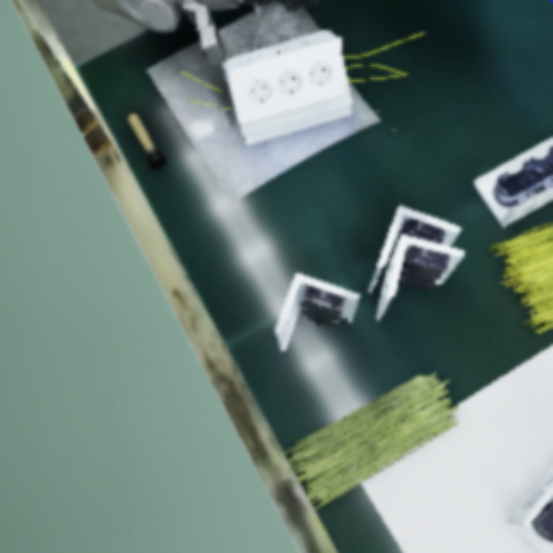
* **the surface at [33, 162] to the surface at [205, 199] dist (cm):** 56.4
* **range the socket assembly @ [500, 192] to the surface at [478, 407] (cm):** 33.3
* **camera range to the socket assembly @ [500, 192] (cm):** 112.6
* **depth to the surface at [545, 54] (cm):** 120.3
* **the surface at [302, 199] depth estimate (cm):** 116.1
